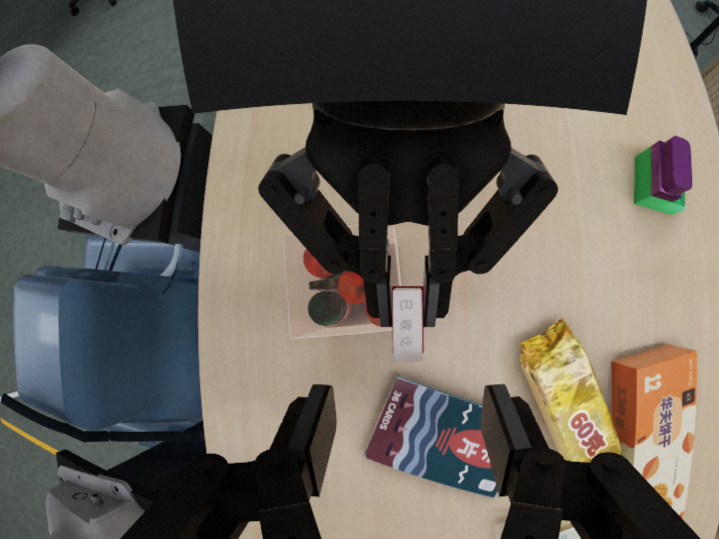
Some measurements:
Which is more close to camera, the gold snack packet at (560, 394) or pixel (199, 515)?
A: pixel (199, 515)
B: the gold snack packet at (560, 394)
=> A
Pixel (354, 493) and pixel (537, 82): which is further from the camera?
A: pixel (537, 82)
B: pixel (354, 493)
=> B
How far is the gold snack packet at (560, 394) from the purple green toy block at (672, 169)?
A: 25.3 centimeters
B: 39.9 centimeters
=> A
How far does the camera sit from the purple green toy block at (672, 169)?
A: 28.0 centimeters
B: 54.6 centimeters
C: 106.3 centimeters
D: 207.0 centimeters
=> A
